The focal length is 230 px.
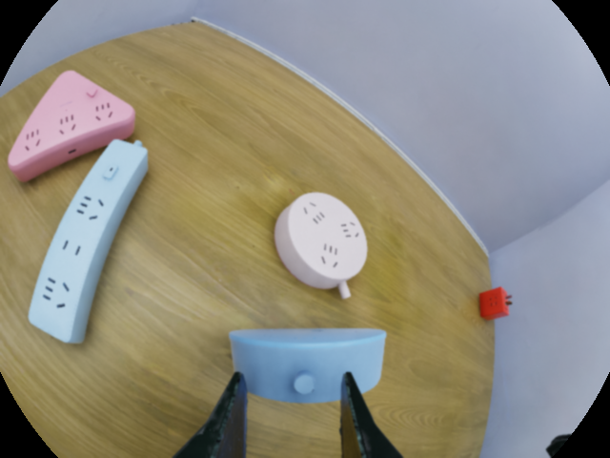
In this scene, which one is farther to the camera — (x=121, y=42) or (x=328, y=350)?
(x=121, y=42)

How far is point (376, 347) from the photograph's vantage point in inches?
4.41

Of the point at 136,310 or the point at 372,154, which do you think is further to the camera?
the point at 372,154

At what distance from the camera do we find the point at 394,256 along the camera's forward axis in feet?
1.041

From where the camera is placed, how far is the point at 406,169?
0.487 metres

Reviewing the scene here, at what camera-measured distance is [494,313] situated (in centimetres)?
37.1

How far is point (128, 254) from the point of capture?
151 millimetres

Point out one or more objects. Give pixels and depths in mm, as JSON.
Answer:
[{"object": "blue round socket", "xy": [324, 364], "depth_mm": 96}, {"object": "light blue long power strip", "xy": [72, 282], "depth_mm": 97}, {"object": "pink round socket", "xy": [314, 240], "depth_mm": 218}, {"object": "red cube socket", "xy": [498, 306], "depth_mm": 366}, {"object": "pink triangular power strip", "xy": [95, 122], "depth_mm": 141}]

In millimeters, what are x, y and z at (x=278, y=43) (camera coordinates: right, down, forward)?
(-63, -447, 433)

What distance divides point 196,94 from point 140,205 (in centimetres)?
19.5

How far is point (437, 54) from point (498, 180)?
0.353 meters

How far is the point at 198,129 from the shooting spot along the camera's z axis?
9.60 inches

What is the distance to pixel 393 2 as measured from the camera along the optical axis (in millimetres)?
283

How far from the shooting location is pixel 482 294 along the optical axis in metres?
0.419

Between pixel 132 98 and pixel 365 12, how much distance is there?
462mm

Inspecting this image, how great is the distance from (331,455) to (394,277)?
235mm

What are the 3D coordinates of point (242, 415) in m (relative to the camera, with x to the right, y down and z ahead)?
(-0.026, 0.076, 0.071)

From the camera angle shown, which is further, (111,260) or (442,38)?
(442,38)
